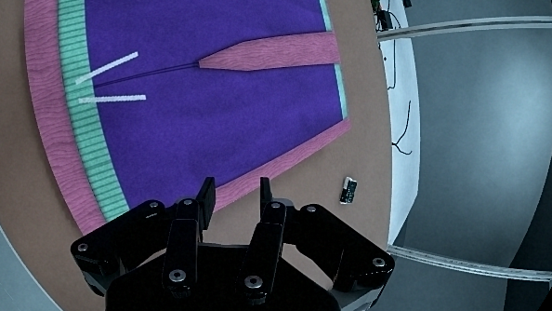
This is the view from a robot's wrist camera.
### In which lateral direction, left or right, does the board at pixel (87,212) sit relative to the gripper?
Left.

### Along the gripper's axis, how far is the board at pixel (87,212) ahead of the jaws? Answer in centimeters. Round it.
1 cm.

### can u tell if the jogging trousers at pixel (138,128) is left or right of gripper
Left.

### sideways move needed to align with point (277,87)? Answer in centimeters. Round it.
Right by 5 cm.

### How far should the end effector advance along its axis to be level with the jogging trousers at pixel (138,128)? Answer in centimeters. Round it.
6 cm.

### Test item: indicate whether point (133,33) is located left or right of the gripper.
Left.

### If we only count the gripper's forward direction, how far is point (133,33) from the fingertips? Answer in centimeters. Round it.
7 cm.

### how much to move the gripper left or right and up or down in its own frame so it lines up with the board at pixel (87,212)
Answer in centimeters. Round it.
Left by 17 cm; down by 5 cm.

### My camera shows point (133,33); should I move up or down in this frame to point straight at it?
Up.

